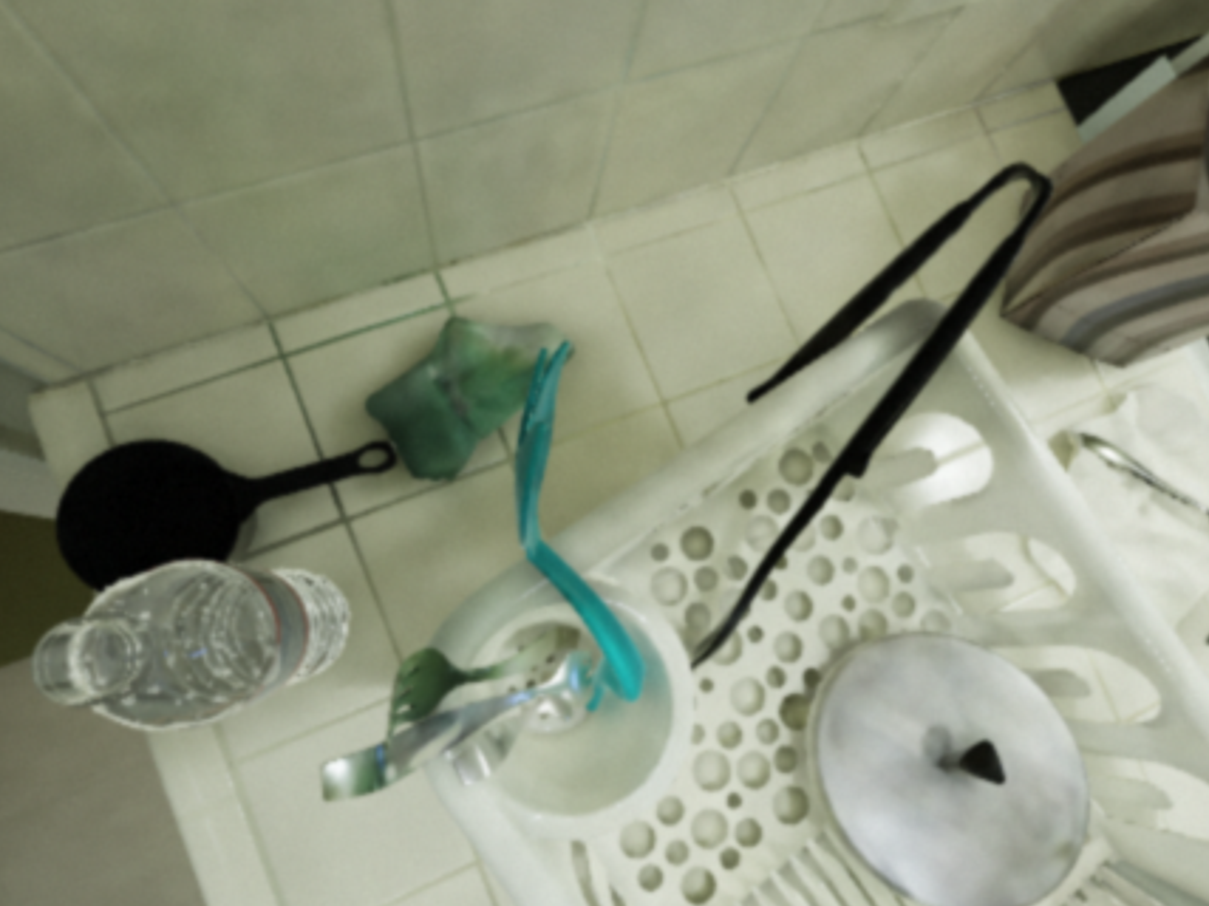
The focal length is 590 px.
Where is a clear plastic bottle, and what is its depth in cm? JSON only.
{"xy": [145, 627], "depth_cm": 17.8}
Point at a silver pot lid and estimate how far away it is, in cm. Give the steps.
Pixel: (958, 780)
Opposite edges: (858, 864), (1037, 685)
Apparent size = √((1037 - 858)² + (864 - 685)²) = 253 px
Actual size ≈ 15.3 cm
Depth = focal length · actual size / apparent size = 590 · 15.3 / 253 = 35.7 cm
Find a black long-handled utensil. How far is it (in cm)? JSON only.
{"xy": [839, 332], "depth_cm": 29.9}
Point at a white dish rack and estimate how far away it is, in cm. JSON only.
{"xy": [641, 751], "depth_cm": 28.8}
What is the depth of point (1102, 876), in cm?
39.2
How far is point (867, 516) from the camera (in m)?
0.41
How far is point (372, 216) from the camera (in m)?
0.32
